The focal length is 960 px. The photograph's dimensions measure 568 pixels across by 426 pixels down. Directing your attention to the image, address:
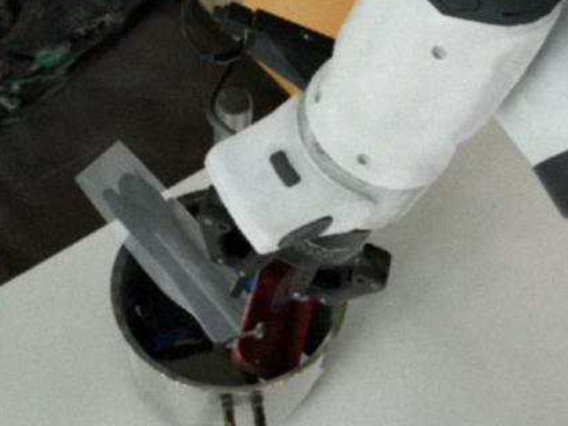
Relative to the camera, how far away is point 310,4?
6.827 feet

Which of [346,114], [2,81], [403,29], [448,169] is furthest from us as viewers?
[2,81]

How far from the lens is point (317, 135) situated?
0.505 meters

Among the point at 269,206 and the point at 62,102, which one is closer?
the point at 269,206

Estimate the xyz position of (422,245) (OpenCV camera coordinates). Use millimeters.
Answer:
(124, 29, 860)

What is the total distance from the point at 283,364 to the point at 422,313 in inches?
6.22

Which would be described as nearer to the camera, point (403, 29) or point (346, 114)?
point (403, 29)

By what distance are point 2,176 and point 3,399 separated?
435 mm

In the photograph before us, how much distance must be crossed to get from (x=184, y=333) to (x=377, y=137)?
363mm

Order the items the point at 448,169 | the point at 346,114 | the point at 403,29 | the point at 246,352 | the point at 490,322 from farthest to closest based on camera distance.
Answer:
1. the point at 448,169
2. the point at 490,322
3. the point at 246,352
4. the point at 346,114
5. the point at 403,29

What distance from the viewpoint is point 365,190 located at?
19.98 inches

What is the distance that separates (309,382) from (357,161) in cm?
28.3

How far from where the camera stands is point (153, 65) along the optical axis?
4.071ft

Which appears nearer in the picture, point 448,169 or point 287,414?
point 287,414

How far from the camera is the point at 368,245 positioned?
2.119 feet

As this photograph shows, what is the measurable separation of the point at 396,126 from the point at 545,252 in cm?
44.9

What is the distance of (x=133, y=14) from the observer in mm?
1291

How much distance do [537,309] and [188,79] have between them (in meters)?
0.585

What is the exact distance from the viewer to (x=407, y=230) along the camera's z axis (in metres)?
0.868

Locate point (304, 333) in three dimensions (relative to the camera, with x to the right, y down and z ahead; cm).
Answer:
(1.6, 9.0, 72.0)

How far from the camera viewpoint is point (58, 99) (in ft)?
3.927

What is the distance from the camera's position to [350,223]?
528 mm

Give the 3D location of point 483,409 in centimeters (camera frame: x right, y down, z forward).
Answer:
(16.0, 15.8, 77.4)
